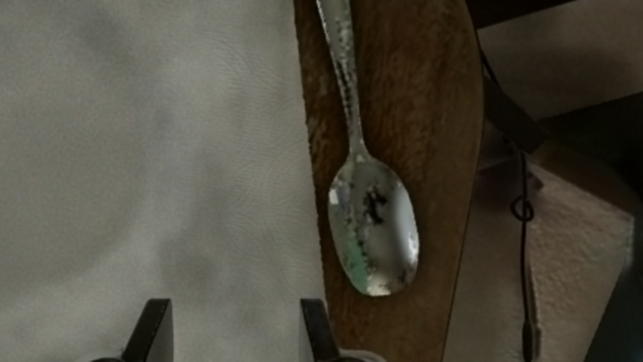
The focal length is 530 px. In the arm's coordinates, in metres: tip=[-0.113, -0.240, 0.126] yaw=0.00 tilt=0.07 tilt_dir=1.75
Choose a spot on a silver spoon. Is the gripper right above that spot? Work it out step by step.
Silver spoon: at (384, 240)
Where the gripper would land: (244, 245)
Offset right in the image: about 0.067 m
Offset up in the image: about 0.002 m
Image right, in the arm's axes = (cos(yaw), sin(yaw)) = (cos(0.00), sin(0.00)) = (1.000, 0.000)
Image up, in the arm's axes = (-sin(yaw), cos(yaw)) = (0.000, 1.000)
Move = offset right * image right + offset up * image up = 0.067 * (1.000, 0.000) + 0.002 * (0.000, 1.000) = (0.067, 0.002) m
Goal = tip + move = (-0.113, -0.240) + (0.067, 0.002) = (-0.046, -0.238) m
Distance to move = sqrt(0.067^2 + 0.002^2) = 0.067 m
Lined up (within 0.02 m)? 0.067 >= 0.02, so no
